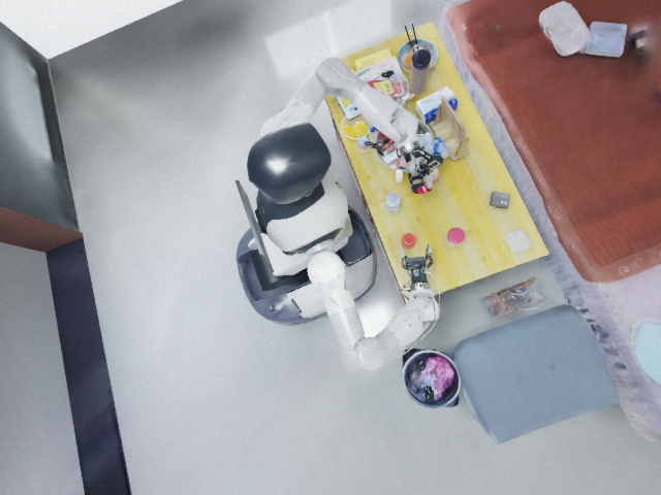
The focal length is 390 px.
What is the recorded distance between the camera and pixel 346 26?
268.5cm

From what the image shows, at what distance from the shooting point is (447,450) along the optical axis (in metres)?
2.04

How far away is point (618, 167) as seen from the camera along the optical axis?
180.2 centimetres

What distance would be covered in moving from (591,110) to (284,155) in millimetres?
1728

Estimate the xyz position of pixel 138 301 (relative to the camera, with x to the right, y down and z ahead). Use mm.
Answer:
(-1217, 344, 2485)

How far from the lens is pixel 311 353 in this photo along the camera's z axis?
225.4 cm

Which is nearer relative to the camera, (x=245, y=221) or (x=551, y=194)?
(x=551, y=194)

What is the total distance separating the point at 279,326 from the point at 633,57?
2.29 metres

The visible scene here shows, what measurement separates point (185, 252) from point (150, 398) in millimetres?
904

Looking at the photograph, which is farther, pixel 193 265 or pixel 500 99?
pixel 193 265

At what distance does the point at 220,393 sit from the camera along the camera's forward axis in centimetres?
228.4

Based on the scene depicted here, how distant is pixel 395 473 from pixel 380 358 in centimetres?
124.6

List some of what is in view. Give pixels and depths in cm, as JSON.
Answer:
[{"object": "bag", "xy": [492, 302], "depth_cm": 201.2}, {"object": "pale grey pillow", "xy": [564, 19], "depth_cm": 192.5}, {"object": "blue-grey stool", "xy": [496, 373], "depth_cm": 173.7}, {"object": "wooden stand", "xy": [444, 129], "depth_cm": 172.1}]

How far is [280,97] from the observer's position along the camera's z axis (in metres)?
2.65

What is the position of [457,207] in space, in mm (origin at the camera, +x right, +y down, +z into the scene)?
(534, -168, 1649)

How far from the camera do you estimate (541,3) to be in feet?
6.67

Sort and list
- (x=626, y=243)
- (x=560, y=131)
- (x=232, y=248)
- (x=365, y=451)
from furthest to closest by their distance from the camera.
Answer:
(x=232, y=248), (x=365, y=451), (x=560, y=131), (x=626, y=243)

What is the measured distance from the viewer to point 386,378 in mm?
2162
